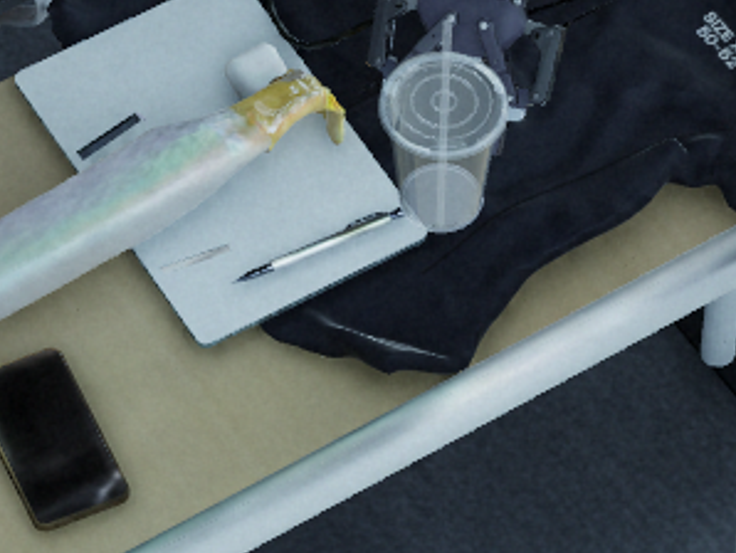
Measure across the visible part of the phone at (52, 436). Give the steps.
Physical size ≈ 7.7 cm
Endpoints: (2, 461), (93, 417)
Size in pixels = sqrt((93 - 2)^2 + (461 - 417)^2) = 101 px
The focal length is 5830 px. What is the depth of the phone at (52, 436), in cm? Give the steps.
Distance from the camera = focal length * physical size / size in pixels = 5830 * 7.7 / 101 = 444.5 cm
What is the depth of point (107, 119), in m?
4.525
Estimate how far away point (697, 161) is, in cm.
451.7
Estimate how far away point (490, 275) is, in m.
4.444
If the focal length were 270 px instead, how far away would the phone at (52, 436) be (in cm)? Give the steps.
Distance from the camera = focal length * physical size / size in pixels = 270 * 7.7 / 101 = 20.6 cm
